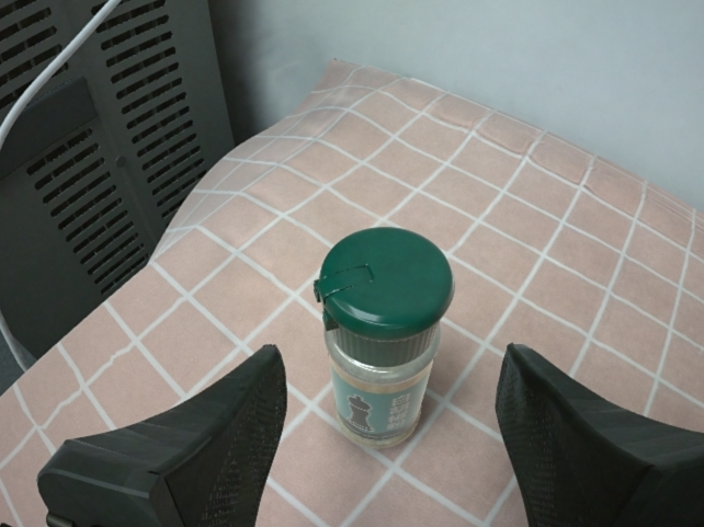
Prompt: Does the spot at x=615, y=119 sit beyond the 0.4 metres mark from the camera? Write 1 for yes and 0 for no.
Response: 0

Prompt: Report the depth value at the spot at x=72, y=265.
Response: 0.380 metres

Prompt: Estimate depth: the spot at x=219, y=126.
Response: 0.456 metres

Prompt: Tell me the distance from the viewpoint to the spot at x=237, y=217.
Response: 0.274 metres

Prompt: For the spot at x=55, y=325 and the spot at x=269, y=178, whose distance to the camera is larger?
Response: the spot at x=55, y=325

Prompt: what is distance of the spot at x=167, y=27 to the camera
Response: 0.338 metres

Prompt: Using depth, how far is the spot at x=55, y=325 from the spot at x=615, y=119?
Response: 0.563 metres

